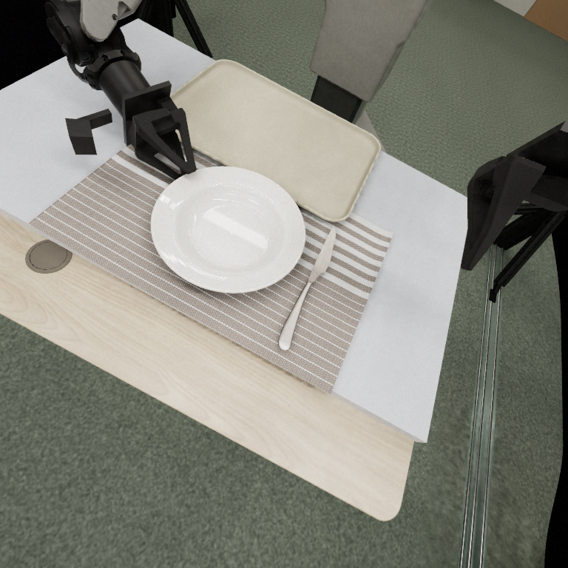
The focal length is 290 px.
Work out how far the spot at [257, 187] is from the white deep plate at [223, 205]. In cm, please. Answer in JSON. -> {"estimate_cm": 5.8}
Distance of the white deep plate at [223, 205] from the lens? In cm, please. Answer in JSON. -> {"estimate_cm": 44.5}
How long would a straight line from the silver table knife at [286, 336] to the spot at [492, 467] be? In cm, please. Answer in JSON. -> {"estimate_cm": 120.6}
